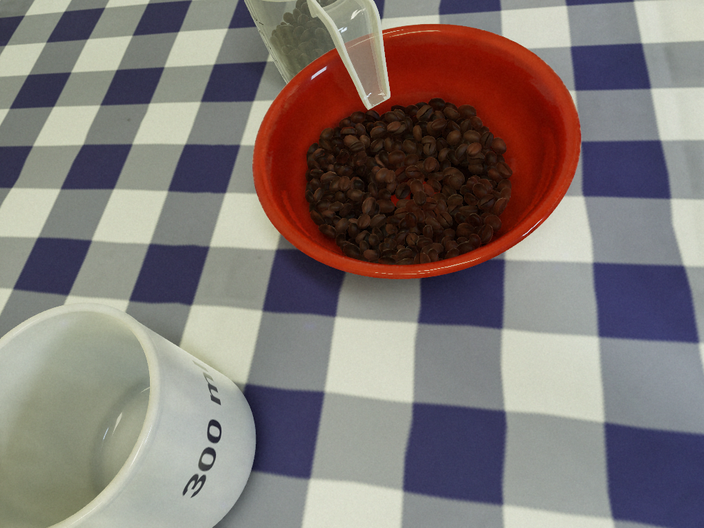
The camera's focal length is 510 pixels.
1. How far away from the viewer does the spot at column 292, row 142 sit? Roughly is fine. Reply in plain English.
The depth of the spot at column 292, row 142 is 0.29 metres.
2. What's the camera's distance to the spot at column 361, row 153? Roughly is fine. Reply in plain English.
By my estimate, the spot at column 361, row 153 is 0.30 metres from the camera.
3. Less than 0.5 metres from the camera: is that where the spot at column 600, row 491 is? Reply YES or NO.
YES
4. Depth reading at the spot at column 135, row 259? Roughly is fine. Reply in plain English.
Looking through the camera, the spot at column 135, row 259 is about 0.32 metres away.
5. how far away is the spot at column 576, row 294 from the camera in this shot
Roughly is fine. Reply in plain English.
The spot at column 576, row 294 is at a depth of 0.26 metres.
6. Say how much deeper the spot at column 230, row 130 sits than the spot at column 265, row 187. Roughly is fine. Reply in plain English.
Measured from the camera, the spot at column 230, row 130 sits behind the spot at column 265, row 187 by 0.10 metres.
